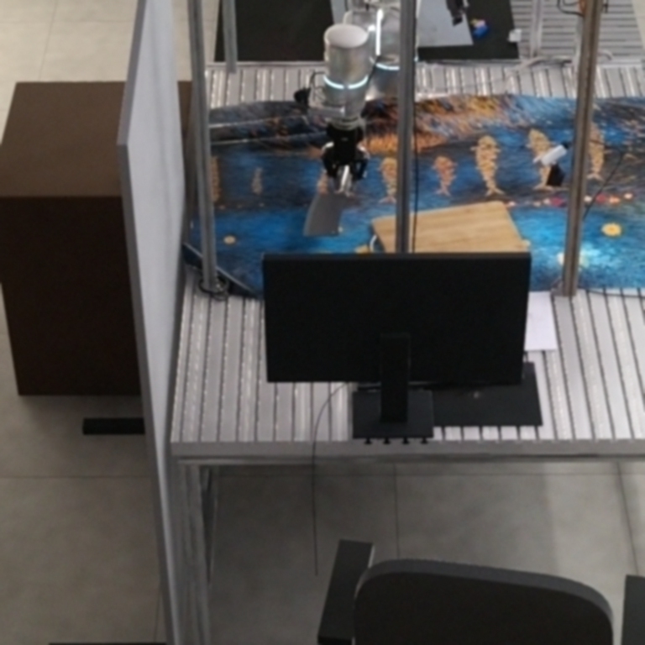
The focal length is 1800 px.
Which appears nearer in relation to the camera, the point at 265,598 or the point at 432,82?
the point at 265,598

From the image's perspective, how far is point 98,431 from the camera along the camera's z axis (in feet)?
16.179

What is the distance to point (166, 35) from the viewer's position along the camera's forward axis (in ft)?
13.475

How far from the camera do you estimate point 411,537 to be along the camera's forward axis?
463.2 cm

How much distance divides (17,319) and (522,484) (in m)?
1.433

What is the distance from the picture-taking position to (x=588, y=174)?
4571 millimetres

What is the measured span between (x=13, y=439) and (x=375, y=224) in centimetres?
124.9

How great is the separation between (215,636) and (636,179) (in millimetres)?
1552

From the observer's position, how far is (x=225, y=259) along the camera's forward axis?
4.312 metres

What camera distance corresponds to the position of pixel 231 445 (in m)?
3.836

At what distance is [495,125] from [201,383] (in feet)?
4.077

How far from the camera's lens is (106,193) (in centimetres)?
463.3

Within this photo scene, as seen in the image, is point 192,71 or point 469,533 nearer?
point 192,71

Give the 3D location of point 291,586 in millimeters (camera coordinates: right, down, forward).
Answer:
(-77, 661, 4508)

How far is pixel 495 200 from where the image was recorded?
448.9 centimetres

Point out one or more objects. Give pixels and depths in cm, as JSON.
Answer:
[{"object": "knife", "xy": [323, 212], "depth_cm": 436.1}]

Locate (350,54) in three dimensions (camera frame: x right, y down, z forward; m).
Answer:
(0.065, -0.616, 4.132)
